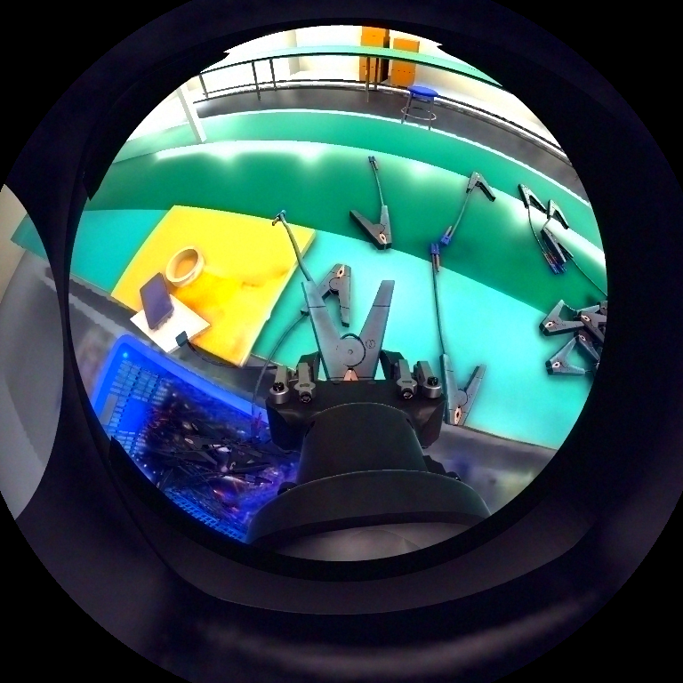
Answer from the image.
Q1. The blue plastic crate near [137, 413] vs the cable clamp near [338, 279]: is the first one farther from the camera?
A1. yes

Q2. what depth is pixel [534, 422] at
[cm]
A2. around 38.1 centimeters

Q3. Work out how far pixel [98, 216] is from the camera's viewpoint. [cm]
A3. around 63.4 centimeters

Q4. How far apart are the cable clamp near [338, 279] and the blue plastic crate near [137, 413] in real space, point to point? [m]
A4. around 0.723 meters

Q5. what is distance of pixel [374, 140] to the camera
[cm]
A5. around 66.1 centimeters

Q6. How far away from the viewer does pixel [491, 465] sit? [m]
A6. around 1.013 meters

